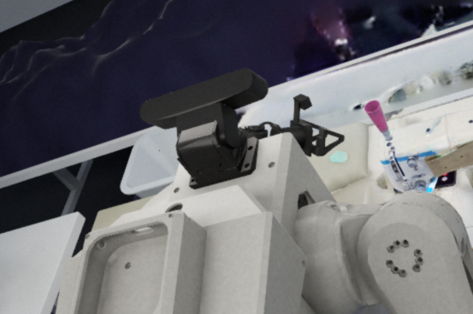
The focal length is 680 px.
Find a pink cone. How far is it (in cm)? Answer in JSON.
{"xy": [377, 118], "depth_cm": 147.9}
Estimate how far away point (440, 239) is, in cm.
76.9
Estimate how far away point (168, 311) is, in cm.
61.8
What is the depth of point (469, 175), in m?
1.663
